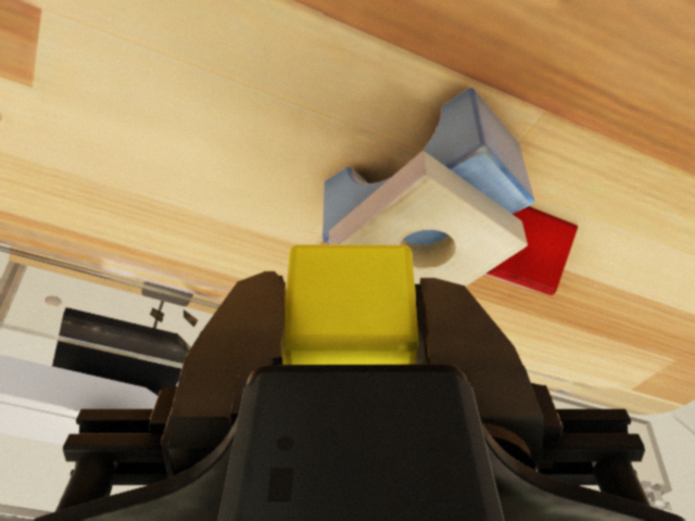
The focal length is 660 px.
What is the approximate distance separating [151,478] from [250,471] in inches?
2.18

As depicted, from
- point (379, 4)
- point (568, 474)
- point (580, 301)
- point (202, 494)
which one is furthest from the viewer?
point (580, 301)

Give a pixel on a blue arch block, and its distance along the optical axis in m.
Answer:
(489, 157), 0.186 m

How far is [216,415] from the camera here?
10.8 centimetres

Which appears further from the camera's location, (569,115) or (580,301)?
(580,301)

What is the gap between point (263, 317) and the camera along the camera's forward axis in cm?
13.3

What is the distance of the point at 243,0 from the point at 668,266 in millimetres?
192

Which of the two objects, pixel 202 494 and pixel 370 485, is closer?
pixel 370 485

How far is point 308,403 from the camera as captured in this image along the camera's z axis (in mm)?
78

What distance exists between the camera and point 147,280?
0.897ft

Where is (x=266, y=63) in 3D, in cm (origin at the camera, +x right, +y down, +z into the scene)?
(-2.4, -5.8, 19.7)

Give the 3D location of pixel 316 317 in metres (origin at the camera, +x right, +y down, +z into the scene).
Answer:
(-0.006, 0.012, 0.139)

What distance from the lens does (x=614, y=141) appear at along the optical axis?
218 mm

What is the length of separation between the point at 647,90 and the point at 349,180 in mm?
96

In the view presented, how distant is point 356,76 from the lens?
20.0 centimetres

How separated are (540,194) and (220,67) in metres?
0.12

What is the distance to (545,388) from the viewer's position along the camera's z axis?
12.1 centimetres

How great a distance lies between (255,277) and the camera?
0.15m
